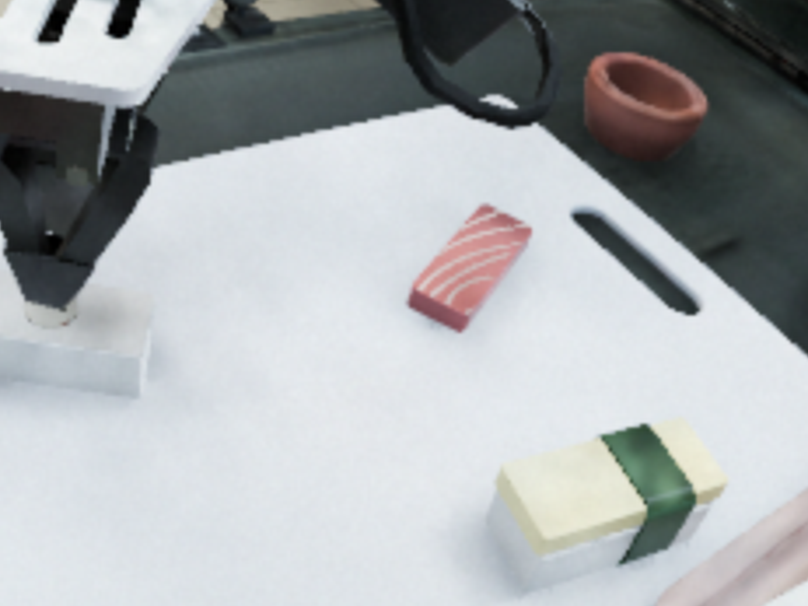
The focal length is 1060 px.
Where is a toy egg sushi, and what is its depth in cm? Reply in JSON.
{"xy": [550, 523], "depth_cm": 31.2}
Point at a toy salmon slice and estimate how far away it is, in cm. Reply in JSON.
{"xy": [466, 260], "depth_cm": 43.4}
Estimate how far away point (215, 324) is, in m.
0.384
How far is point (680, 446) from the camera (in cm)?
34.9
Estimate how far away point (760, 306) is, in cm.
50.0
